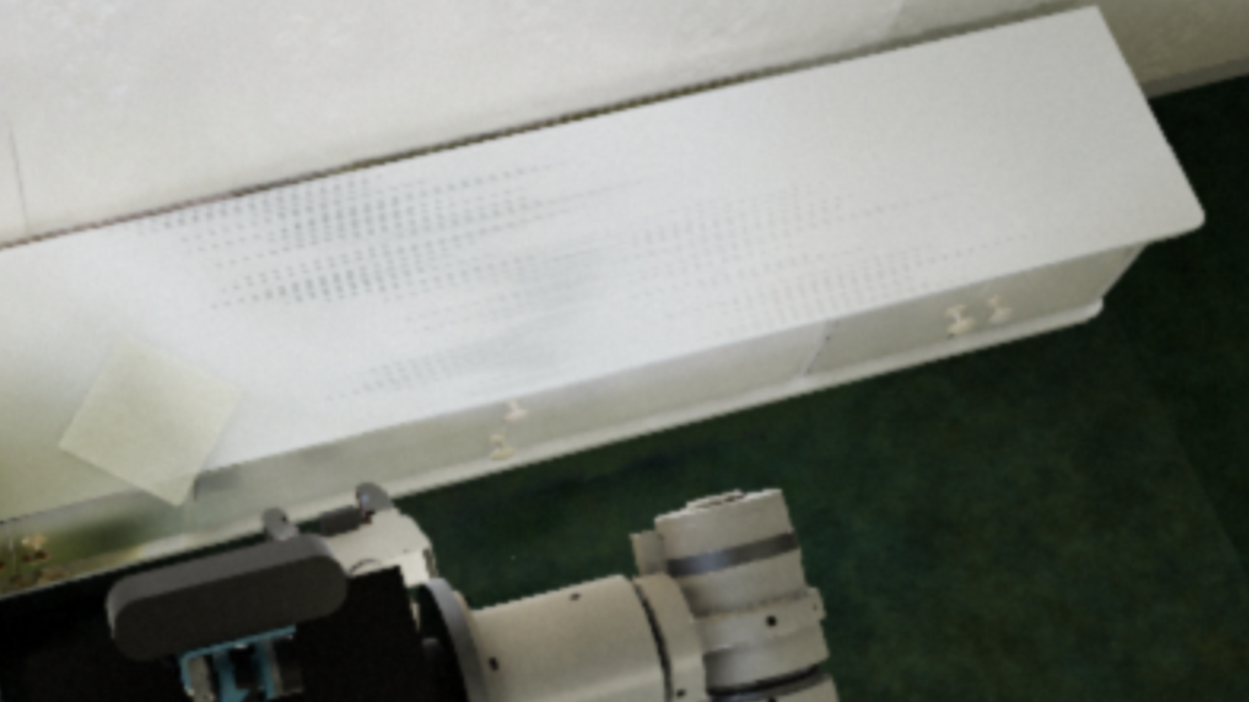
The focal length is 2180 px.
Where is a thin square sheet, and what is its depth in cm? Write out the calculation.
Position in the image: (176, 417)
Edge pixels: (92, 389), (212, 449)
Apparent size = √((212 − 92)² + (449 − 389)²) = 134 px
Actual size ≈ 16.0 cm
Depth = focal length × actual size / apparent size = 2180 × 16.0 / 134 = 260.3 cm
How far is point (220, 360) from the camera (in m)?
2.595
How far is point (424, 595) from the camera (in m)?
1.685
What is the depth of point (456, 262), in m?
2.680
